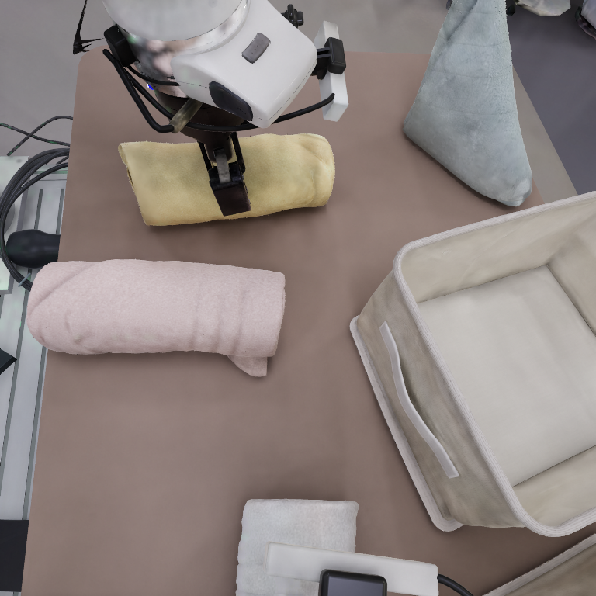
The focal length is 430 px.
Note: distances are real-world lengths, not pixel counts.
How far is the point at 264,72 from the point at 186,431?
30.6 centimetres

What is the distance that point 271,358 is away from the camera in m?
0.437

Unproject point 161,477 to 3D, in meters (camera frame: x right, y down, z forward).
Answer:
(-0.121, 0.158, 0.378)

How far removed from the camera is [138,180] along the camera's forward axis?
1.358ft

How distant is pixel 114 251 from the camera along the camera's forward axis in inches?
18.48

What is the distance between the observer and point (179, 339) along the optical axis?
375 millimetres

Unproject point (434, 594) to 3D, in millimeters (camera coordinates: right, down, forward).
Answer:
(61, 132, 191)

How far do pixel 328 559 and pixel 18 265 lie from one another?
23.32 inches

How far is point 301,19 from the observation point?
0.338m

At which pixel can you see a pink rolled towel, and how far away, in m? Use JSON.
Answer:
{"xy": [123, 296], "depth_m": 0.366}

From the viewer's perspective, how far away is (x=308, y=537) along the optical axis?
300 mm

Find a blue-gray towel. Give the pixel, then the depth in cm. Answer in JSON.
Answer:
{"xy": [472, 68], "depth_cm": 47.6}

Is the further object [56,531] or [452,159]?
[452,159]

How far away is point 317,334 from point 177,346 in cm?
14.7

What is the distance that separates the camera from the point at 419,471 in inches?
15.84

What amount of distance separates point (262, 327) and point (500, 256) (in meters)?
0.262

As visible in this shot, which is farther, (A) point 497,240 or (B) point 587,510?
(A) point 497,240

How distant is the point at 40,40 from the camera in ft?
6.118

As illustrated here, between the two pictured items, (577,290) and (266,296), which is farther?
(577,290)
